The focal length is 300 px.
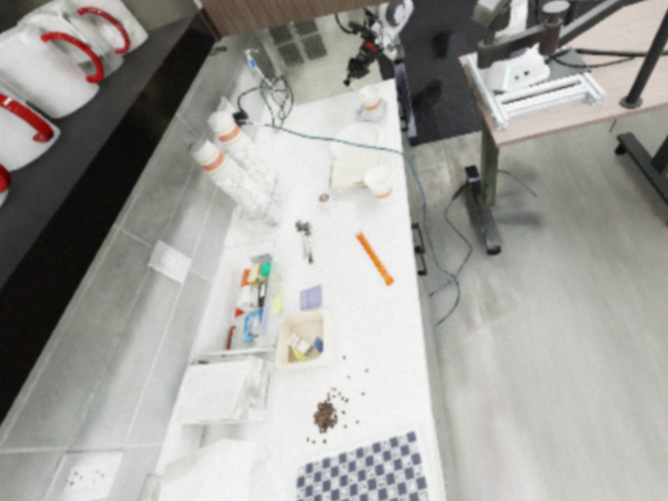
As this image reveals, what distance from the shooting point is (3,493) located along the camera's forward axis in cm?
55.4

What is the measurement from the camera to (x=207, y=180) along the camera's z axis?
1.020 m

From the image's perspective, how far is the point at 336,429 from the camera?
0.756 metres

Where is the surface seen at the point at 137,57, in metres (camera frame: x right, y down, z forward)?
(-0.323, -0.333, 0.532)

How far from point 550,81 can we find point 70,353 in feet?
4.984

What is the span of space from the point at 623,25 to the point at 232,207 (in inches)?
65.37

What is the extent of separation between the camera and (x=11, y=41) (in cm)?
41.3

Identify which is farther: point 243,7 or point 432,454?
point 432,454

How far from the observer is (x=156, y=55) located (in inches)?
19.78

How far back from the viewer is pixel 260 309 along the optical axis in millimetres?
987

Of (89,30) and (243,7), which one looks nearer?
(89,30)

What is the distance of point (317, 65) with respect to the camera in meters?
1.338

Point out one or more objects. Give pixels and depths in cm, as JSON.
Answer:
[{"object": "mug", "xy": [7, 128], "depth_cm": 40.1}, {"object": "checkerboard calibration board", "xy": [385, 490], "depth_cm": 63.4}]

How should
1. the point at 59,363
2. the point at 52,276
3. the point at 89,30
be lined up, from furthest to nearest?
1. the point at 59,363
2. the point at 89,30
3. the point at 52,276

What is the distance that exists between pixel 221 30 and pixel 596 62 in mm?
1278

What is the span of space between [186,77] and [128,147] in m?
0.192

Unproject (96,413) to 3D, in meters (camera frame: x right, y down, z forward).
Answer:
(-0.442, 0.306, 0.676)

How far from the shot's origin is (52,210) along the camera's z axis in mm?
340
